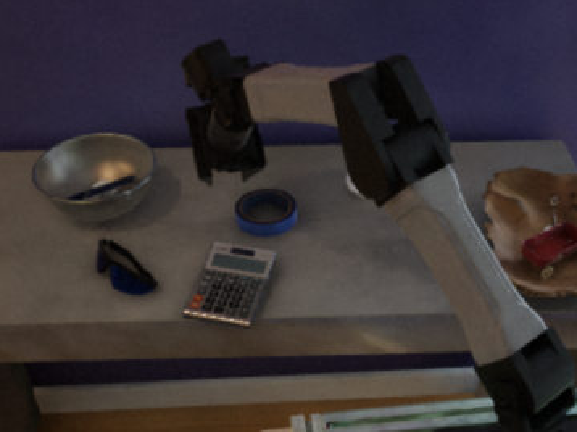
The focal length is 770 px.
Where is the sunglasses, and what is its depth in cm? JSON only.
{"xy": [142, 281], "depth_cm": 111.8}
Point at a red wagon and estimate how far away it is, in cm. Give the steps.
Position in the image: (548, 253)
Edges: (523, 261), (569, 222)
Apparent size = sqrt((569 - 523)^2 + (261 - 222)^2) = 60 px
Physical size ≈ 9.1 cm
Depth = focal length * physical size / apparent size = 770 * 9.1 / 60 = 116.8 cm
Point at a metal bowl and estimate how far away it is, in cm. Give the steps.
Position in the image: (81, 152)
Edges: (32, 176), (151, 176)
Apparent size = 151 - 32 = 119 px
Physical size ≈ 19.1 cm
Depth = focal length * physical size / apparent size = 770 * 19.1 / 119 = 123.6 cm
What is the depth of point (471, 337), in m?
0.79
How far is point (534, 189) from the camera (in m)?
1.25
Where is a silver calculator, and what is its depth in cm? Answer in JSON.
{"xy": [228, 294], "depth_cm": 110.7}
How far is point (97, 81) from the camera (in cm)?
133.6
